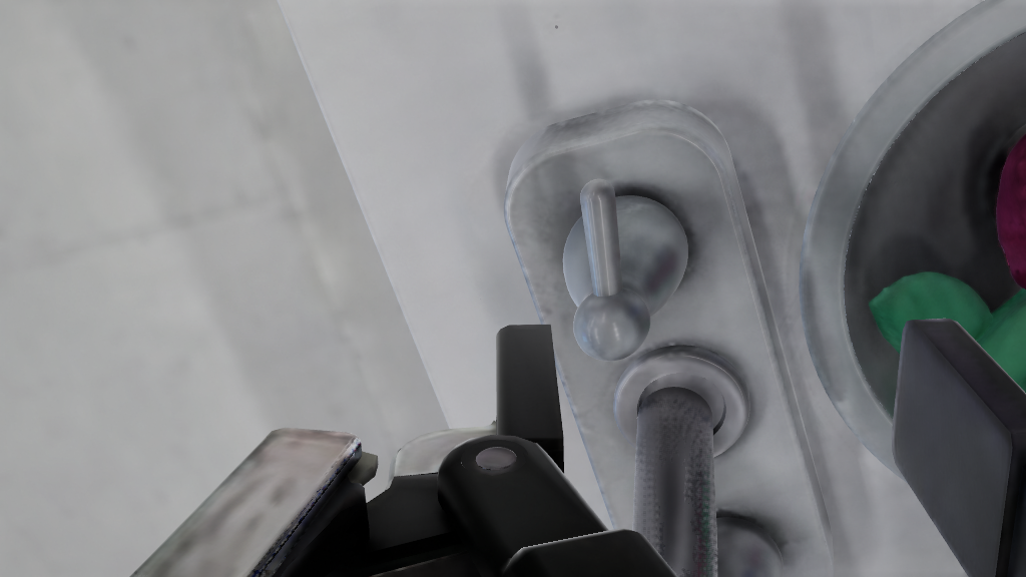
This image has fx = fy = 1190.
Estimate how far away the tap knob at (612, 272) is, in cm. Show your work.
Actual span ≈ 2.7 cm
Edges: (563, 258), (674, 291)
Apparent span = √((674 − 563)² + (291 − 258)²) = 116 px
Distance = focal length × actual span ÷ apparent span = 1190 × 2.7 ÷ 116 = 27.7 cm
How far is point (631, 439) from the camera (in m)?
0.32
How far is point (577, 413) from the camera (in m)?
0.32
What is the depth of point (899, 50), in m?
0.28
